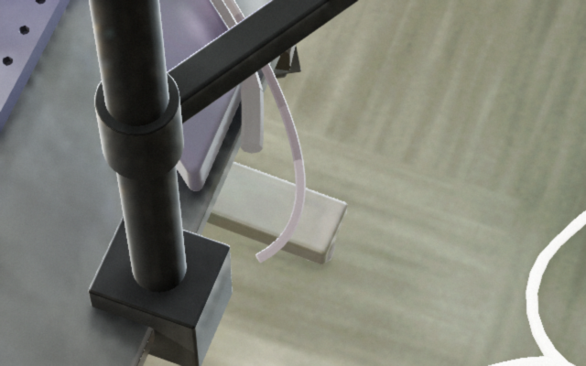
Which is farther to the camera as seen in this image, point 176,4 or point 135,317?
point 176,4

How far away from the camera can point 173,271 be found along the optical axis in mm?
1158

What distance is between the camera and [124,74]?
3.113ft

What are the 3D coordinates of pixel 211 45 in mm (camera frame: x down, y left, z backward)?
(-73, 43, -1032)

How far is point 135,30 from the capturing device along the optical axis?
0.915m

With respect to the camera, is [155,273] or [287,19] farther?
[155,273]

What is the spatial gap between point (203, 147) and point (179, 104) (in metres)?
0.213

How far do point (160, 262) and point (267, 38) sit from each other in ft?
0.572

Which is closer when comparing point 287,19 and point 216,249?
point 287,19

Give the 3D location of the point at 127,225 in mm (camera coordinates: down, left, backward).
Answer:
(24, 95, -1111)

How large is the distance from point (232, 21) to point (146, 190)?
243mm

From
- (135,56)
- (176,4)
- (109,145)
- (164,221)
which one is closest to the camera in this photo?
(135,56)

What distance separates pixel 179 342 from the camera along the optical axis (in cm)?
119.4

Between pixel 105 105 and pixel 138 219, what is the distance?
0.109 m

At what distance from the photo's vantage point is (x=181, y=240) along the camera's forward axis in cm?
114.0

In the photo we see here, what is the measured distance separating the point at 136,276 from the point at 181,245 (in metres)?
0.043

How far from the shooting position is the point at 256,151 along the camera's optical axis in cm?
123.7

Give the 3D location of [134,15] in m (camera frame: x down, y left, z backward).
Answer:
(-0.078, 0.074, -0.903)

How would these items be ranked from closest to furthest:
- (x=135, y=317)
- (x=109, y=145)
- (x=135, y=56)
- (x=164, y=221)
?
(x=135, y=56), (x=109, y=145), (x=164, y=221), (x=135, y=317)

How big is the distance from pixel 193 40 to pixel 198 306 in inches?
7.24

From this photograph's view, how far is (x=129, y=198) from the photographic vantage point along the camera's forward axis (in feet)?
3.517

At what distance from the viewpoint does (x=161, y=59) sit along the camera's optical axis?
37.65 inches

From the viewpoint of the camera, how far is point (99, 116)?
3.272 ft
